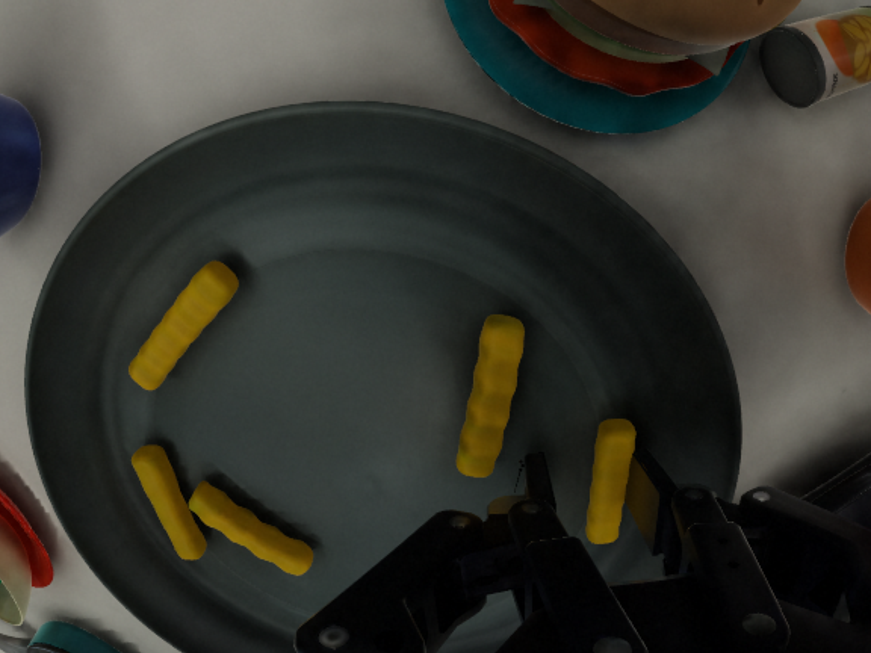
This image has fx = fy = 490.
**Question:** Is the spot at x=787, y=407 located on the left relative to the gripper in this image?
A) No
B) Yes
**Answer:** A)

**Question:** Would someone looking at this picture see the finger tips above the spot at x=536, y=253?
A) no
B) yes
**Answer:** A)

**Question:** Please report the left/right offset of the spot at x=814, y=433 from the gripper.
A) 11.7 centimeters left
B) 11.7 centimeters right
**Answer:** B)

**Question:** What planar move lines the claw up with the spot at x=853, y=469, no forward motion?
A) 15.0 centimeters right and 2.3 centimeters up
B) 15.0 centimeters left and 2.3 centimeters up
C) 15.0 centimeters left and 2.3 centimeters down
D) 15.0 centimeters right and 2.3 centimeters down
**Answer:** D)

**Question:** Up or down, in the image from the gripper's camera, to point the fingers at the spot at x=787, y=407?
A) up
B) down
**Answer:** A)

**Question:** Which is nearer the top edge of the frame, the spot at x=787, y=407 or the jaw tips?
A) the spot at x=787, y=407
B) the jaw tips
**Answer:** A)

